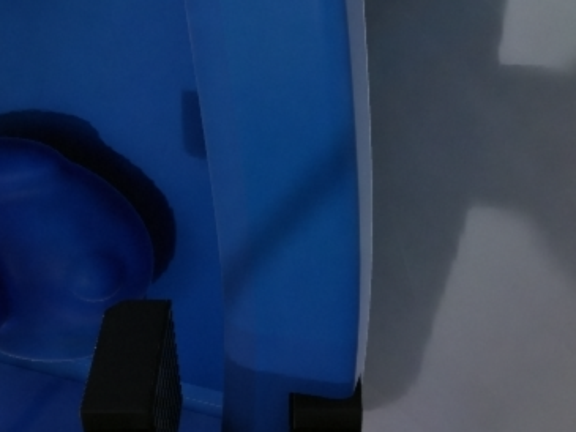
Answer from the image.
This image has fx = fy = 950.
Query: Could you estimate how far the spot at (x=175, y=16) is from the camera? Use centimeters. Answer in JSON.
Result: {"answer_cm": 16.4}
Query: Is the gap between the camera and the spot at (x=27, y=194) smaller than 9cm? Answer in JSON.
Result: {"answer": false}
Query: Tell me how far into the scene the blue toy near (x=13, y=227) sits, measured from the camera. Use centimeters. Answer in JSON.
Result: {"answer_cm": 17.2}
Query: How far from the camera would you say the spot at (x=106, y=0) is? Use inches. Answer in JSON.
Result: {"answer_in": 6.6}
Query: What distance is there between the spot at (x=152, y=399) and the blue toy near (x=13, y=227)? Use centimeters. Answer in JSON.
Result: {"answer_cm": 7.7}
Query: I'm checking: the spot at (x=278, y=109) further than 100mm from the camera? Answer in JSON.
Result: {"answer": false}
